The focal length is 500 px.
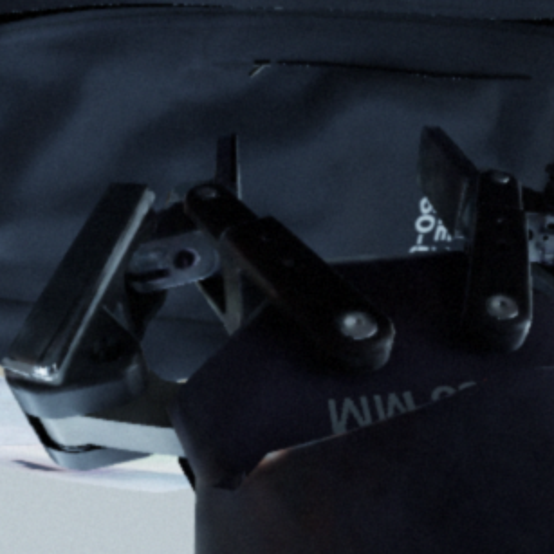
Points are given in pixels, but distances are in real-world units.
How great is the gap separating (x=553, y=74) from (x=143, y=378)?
0.220 meters

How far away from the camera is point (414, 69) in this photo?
205 mm

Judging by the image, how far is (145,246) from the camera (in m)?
0.113

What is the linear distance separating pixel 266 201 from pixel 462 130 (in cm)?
9.8

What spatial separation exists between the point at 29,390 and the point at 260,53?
0.570 ft

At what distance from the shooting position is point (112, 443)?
0.082 metres

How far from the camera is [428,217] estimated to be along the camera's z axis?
24.7 centimetres

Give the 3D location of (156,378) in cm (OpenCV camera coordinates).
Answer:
(-2.1, 1.8, 8.5)

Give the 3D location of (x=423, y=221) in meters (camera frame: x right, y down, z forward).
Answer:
(0.075, -0.027, 0.248)

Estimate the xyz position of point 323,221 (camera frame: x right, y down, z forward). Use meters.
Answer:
(0.022, -0.026, 0.234)

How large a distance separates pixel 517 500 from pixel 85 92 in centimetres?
21.0

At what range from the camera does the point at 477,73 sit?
20.4cm

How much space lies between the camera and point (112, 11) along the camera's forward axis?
175 millimetres

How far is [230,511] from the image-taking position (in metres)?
0.052

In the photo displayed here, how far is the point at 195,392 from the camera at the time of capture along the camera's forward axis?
0.249 feet

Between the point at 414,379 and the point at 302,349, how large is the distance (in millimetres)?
19

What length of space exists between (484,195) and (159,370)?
21.8 centimetres

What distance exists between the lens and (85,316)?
8.3 cm
